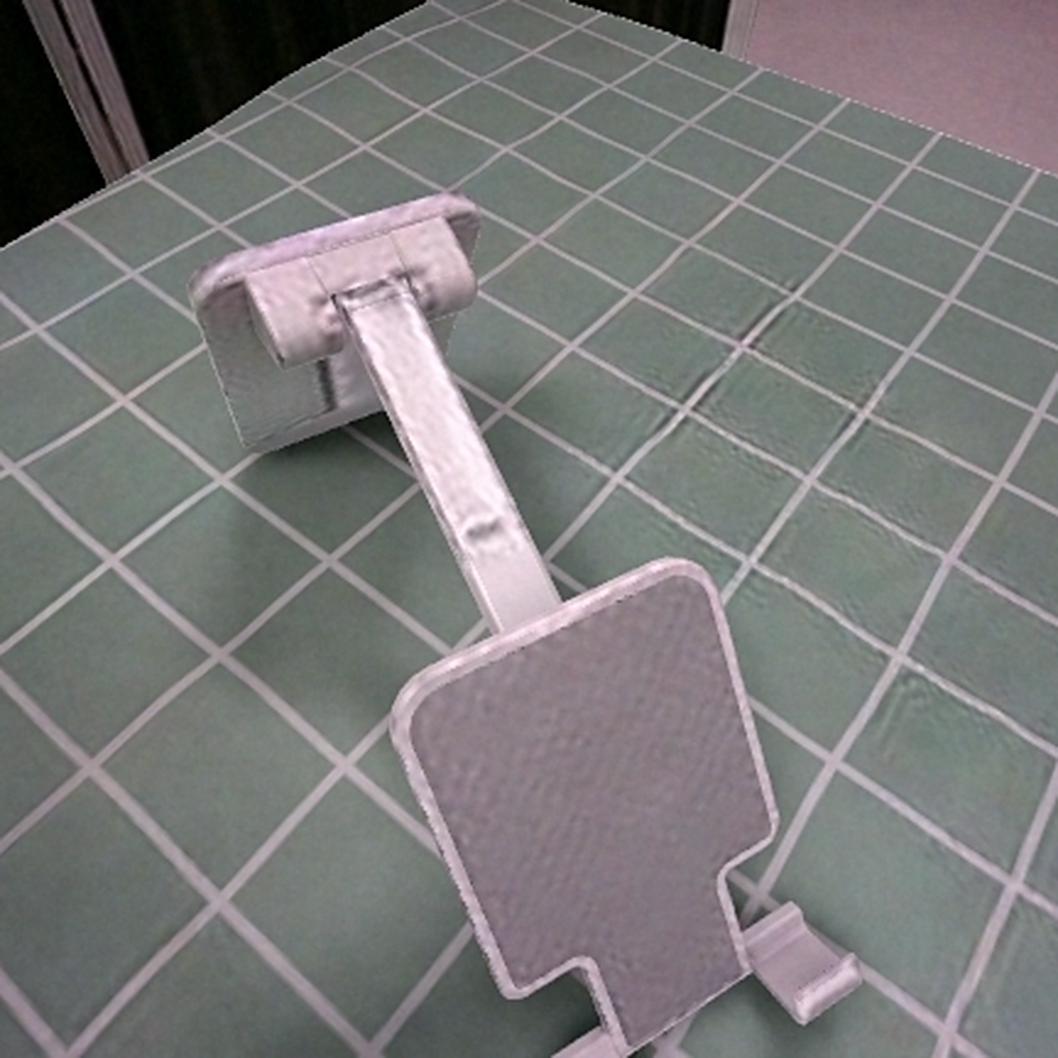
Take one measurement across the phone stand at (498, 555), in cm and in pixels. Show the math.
Real size: about 17.9 cm
Endpoints: (342, 222), (707, 1001)
Apparent size = sqrt((707 - 342)^2 + (1001 - 222)^2) = 860 px
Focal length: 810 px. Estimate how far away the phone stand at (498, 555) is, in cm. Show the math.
Distance = focal length * real size / apparent size = 810 * 17.9 / 860 = 16.9 cm
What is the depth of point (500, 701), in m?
0.142
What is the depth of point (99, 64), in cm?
51.5
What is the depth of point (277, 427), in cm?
24.2
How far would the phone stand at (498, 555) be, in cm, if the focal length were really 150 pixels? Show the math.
Distance = focal length * real size / apparent size = 150 * 17.9 / 860 = 3.1 cm
